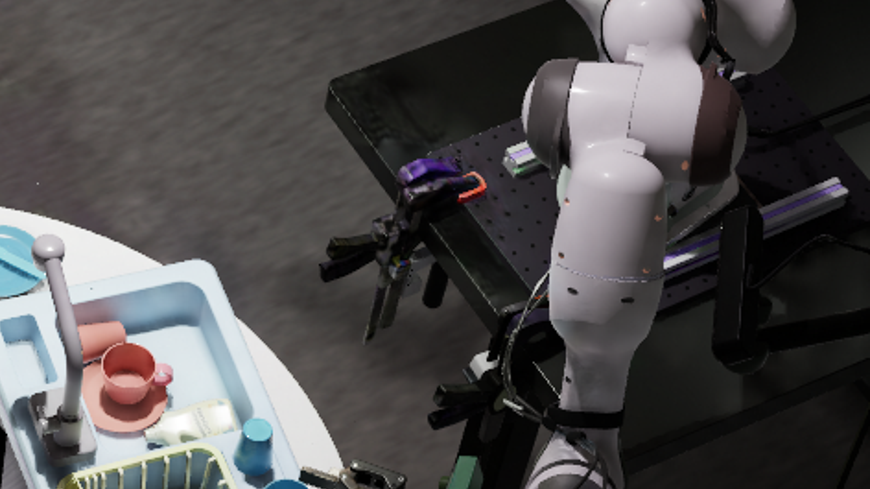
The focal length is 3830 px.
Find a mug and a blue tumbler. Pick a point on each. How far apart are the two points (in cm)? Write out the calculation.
Mug: at (128, 384), depth ~ 402.2 cm
Blue tumbler: at (257, 451), depth ~ 387.2 cm
Gap across the image ~ 15.2 cm
Depth gap = 402.2 - 387.2 = 15.0 cm
Straight-line distance = sqrt(gap across the image**2 + depth gap**2) = sqrt(15.2**2 + 15.0**2) = 21.4 cm
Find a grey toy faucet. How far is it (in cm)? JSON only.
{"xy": [56, 408], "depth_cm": 390.6}
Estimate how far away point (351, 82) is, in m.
4.425
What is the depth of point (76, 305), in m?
4.014
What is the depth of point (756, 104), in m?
4.475
